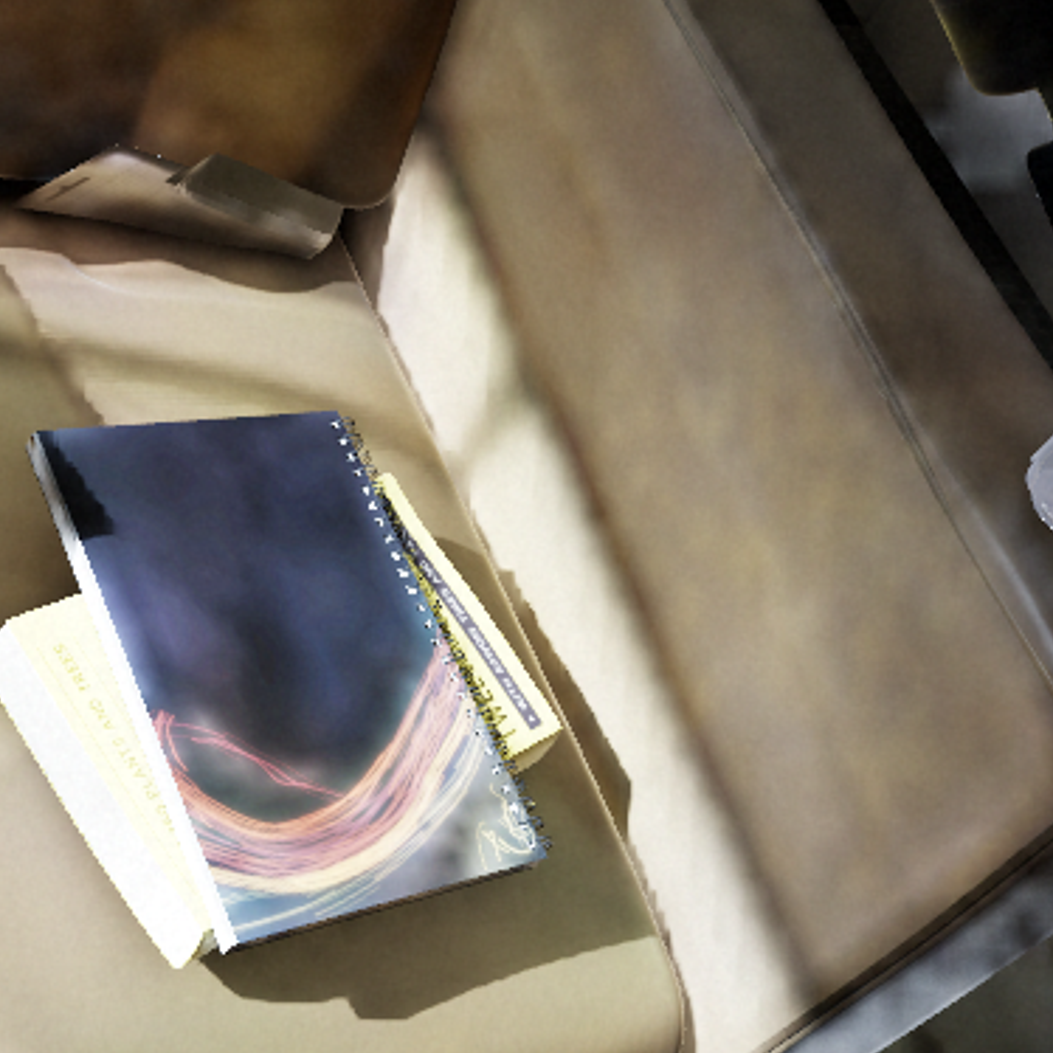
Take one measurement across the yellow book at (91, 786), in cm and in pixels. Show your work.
Actual size ≈ 13.0 cm
Edges: (24, 614), (154, 945)
Apparent size = √((154 − 24)² + (945 − 614)²) = 356 px
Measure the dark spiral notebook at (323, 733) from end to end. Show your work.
Actual size ≈ 21.8 cm
Edges: (201, 419), (391, 908)
Apparent size = √((391 − 201)² + (908 − 419)²) = 525 px
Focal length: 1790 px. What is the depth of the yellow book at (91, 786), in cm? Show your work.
Distance from the camera = focal length × actual size ÷ apparent size = 1790 × 13.0 ÷ 356 = 65.4 cm
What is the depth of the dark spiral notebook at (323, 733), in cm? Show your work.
Distance from the camera = focal length × actual size ÷ apparent size = 1790 × 21.8 ÷ 525 = 74.3 cm
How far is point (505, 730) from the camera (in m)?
0.748
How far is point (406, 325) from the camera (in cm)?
100.0
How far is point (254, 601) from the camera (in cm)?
70.7
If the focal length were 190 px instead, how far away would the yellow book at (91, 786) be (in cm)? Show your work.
Distance from the camera = focal length × actual size ÷ apparent size = 190 × 13.0 ÷ 356 = 6.9 cm
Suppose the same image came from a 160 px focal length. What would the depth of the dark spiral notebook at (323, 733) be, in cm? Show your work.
Distance from the camera = focal length × actual size ÷ apparent size = 160 × 21.8 ÷ 525 = 6.6 cm
